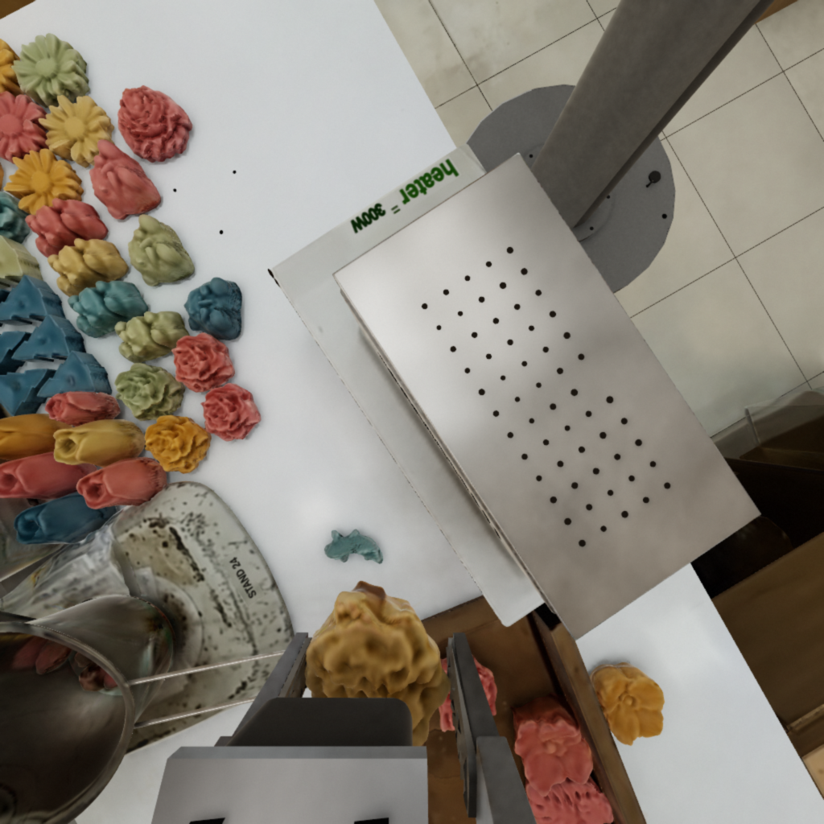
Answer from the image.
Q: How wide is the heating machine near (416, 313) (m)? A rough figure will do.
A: around 0.13 meters
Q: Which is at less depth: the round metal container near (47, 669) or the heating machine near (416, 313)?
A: the heating machine
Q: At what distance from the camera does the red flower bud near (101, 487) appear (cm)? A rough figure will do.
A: around 22 centimeters
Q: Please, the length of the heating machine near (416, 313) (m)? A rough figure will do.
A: around 0.24 meters
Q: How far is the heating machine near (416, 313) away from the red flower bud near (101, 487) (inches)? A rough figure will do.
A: around 11 inches
